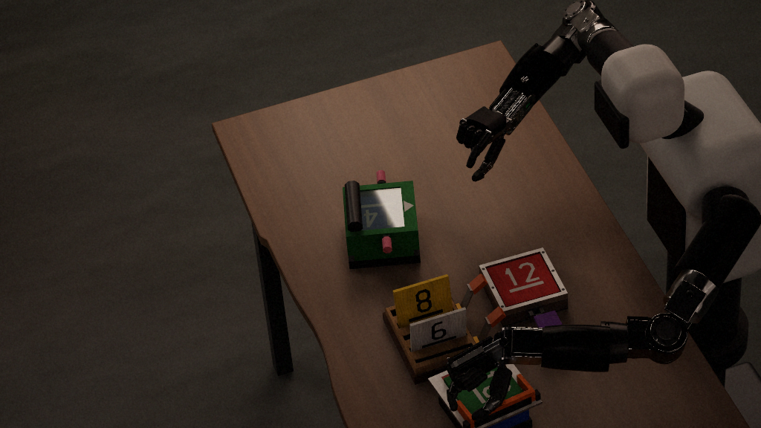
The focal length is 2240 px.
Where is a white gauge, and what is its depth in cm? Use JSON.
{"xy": [456, 328], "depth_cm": 428.6}
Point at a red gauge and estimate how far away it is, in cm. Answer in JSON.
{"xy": [530, 277], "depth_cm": 440.6}
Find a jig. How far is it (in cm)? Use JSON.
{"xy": [546, 316], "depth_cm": 430.0}
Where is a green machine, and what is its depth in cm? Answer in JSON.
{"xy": [381, 229], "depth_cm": 446.0}
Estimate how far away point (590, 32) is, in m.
4.452
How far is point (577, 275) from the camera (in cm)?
446.0
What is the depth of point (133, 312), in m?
5.514
